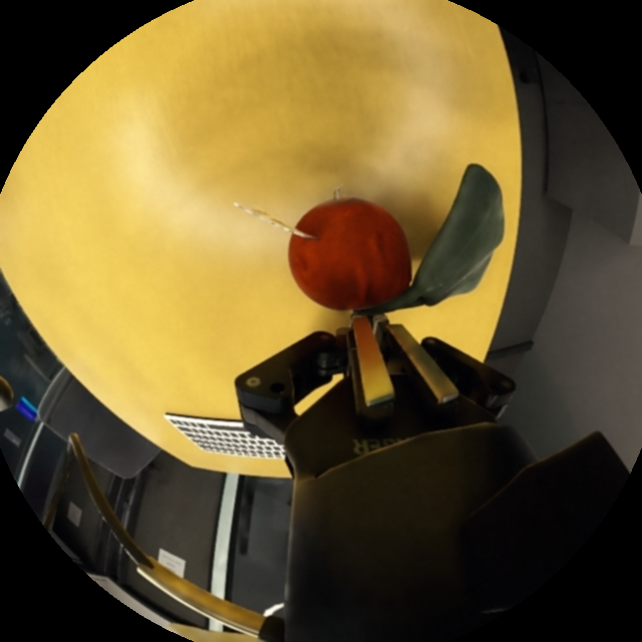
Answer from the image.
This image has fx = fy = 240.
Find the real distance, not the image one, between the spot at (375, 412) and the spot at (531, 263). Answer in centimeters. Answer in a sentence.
The segment joining the spot at (375, 412) and the spot at (531, 263) has a length of 189.6 cm.
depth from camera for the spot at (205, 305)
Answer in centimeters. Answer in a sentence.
The camera sees the spot at (205, 305) at a depth of 23.0 cm.
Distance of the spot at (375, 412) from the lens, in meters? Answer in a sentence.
The estimated depth of the spot at (375, 412) from the camera is 0.069 m.
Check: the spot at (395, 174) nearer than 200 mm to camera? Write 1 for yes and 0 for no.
1
